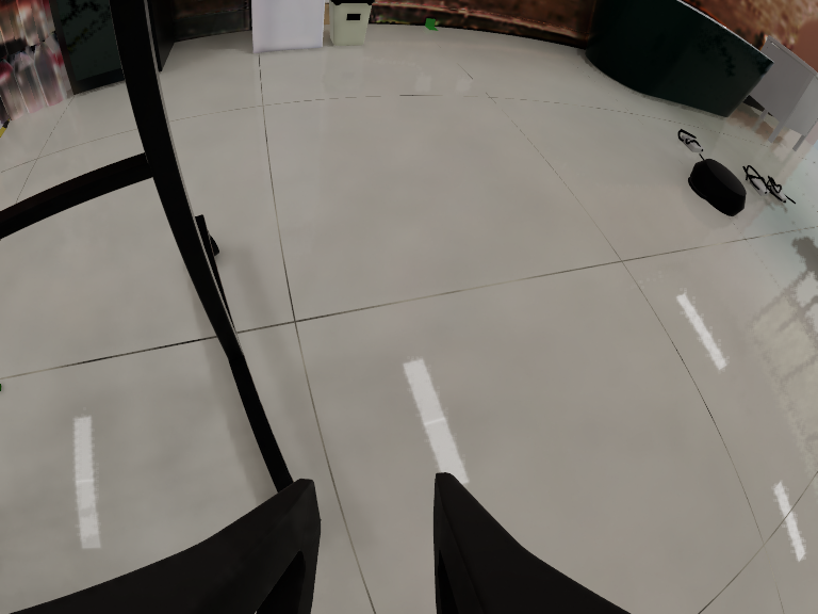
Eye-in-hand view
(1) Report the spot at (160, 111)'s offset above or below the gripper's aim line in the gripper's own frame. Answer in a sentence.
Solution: The gripper's vertical error to the spot at (160, 111), expressed in its own frame, is 13.5 cm up.
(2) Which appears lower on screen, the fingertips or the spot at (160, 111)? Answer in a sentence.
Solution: The fingertips are lower in the picture.
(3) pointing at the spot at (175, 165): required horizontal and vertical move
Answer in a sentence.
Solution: Along its own axes, the gripper should go toward the spot at (175, 165) by 18.7 cm left and 9.5 cm up.
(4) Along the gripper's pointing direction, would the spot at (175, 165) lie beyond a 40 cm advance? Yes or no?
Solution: no
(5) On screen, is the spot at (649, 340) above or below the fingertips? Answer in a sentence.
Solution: The spot at (649, 340) appears above the fingertips in the shot.
